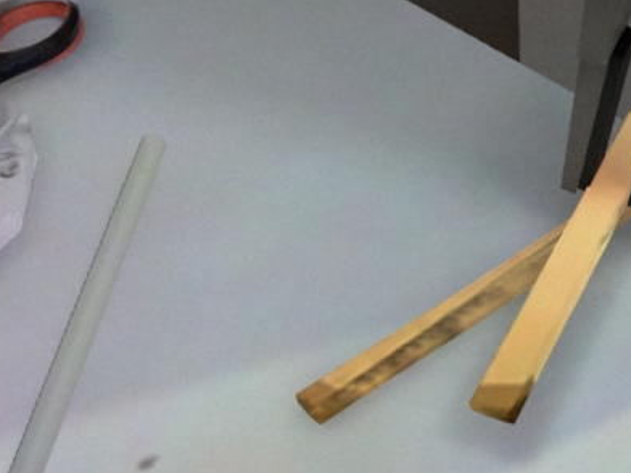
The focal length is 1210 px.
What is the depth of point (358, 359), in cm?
29.0
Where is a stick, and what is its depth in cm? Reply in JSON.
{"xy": [622, 158], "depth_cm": 31.0}
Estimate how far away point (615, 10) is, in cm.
25.7
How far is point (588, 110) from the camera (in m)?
0.28
